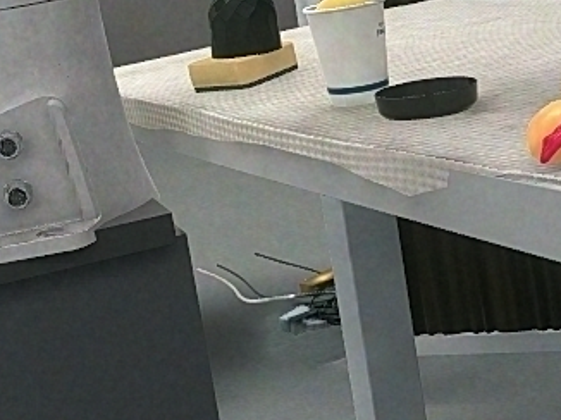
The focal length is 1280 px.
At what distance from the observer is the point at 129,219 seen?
2.487 ft

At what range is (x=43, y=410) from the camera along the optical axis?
0.771m

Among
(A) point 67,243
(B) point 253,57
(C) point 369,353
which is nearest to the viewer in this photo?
(A) point 67,243

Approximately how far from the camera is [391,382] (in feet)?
5.837

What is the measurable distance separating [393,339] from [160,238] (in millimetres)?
1048

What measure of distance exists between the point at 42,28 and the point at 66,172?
8.7 centimetres

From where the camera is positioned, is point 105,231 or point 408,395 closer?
point 105,231

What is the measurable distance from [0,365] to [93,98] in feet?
0.550

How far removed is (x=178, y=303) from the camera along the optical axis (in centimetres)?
78.6

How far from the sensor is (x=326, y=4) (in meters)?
1.092

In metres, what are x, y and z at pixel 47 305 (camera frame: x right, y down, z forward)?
(-0.139, 0.057, 0.760)

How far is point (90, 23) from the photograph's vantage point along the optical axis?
2.532 ft

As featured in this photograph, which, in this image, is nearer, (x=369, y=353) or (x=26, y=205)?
(x=26, y=205)

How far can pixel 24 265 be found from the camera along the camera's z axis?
2.414 ft

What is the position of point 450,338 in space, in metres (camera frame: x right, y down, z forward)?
(0.276, 0.208, 2.129)

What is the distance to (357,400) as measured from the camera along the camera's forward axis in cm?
181.4

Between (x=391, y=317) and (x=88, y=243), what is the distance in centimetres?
106.5
